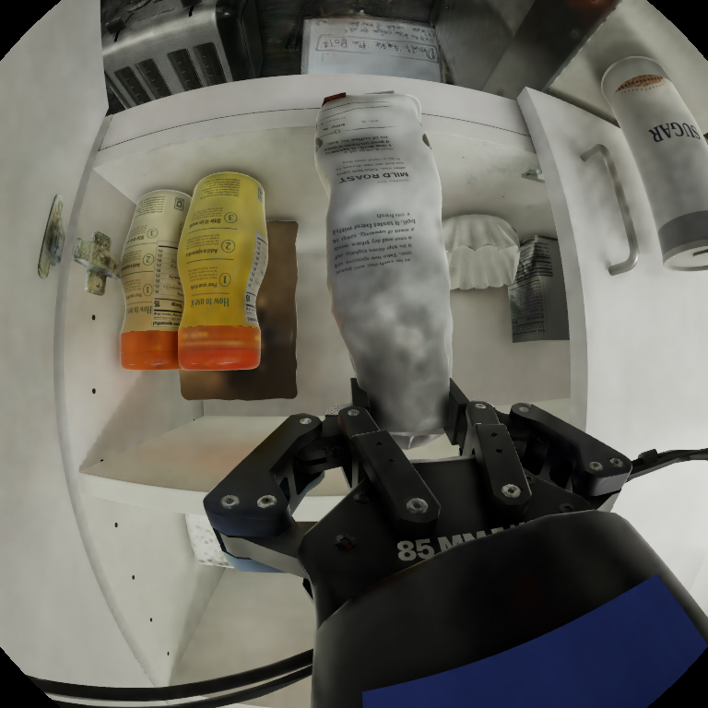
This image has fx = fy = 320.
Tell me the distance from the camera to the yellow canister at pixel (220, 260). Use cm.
22.5
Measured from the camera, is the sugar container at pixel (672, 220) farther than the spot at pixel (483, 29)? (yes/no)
no
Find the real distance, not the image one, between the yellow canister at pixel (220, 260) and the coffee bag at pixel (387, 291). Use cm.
14.8
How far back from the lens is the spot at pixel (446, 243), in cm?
30.7
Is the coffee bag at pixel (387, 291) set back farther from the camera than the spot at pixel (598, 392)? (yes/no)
no
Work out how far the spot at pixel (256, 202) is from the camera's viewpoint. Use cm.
24.9
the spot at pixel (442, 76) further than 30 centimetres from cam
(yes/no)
yes
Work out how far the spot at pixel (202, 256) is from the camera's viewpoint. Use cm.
22.1
